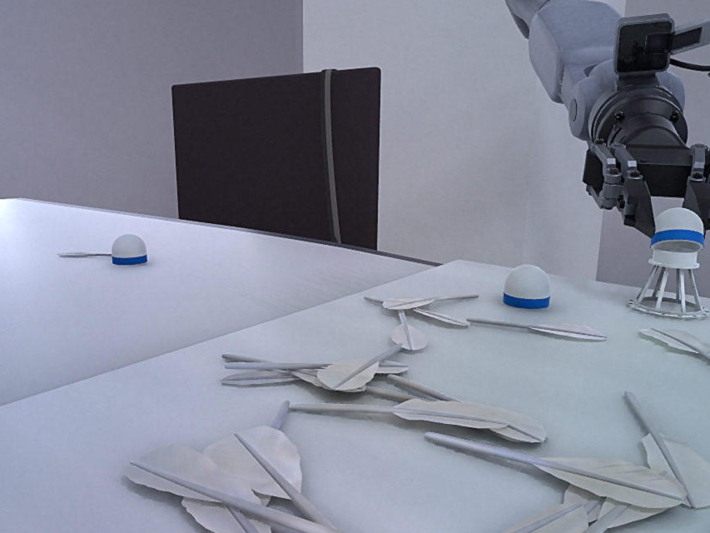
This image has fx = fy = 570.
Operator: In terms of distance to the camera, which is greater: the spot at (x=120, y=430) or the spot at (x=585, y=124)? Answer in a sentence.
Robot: When the spot at (x=120, y=430) and the spot at (x=585, y=124) are compared by camera distance, the farther is the spot at (x=585, y=124).
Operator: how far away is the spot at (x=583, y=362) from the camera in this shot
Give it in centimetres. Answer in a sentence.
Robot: In this image, the depth of the spot at (x=583, y=362) is roughly 24.5 cm.
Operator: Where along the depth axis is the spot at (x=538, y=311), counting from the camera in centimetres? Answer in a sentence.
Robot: From the lens, the spot at (x=538, y=311) is about 32.3 cm away.
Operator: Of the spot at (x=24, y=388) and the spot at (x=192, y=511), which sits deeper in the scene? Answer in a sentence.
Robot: Out of the spot at (x=24, y=388) and the spot at (x=192, y=511), the one further from the camera is the spot at (x=24, y=388).
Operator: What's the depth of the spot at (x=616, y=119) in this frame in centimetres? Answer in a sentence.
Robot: Measured from the camera, the spot at (x=616, y=119) is 47.2 cm away.
